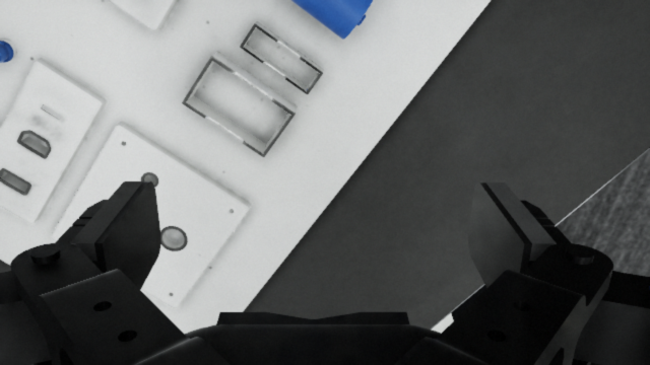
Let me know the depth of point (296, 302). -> Maybe 17.9 inches.
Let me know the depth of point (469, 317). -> Maybe 3.1 inches.
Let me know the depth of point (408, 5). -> Maybe 14.1 inches.
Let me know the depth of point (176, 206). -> Maybe 16.0 inches.
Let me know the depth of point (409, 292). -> Maybe 17.7 inches.
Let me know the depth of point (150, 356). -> Maybe 2.7 inches.
